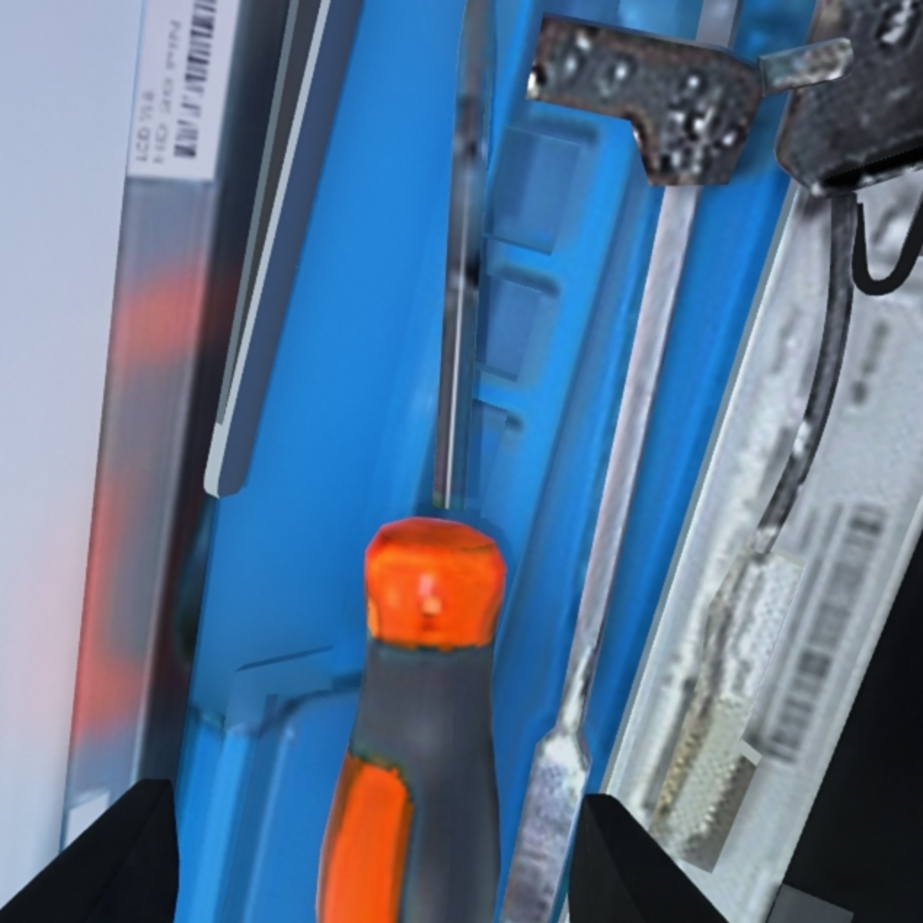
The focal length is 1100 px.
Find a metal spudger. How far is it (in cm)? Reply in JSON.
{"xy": [552, 781], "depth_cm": 16.0}
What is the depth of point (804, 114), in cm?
12.0
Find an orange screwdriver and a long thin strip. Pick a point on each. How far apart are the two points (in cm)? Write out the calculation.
Orange screwdriver: pixel (392, 868), depth ≈ 15.1 cm
Long thin strip: pixel (300, 150), depth ≈ 15.1 cm
Difference in the image plane ≈ 9.9 cm
Depth difference = 15.1 - 15.1 = 0.0 cm
Straight-line distance = √(difference in the image plane² + depth difference²) = √(9.9² + 0.0²) = 9.9 cm
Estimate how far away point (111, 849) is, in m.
0.091
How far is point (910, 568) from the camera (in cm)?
13.0
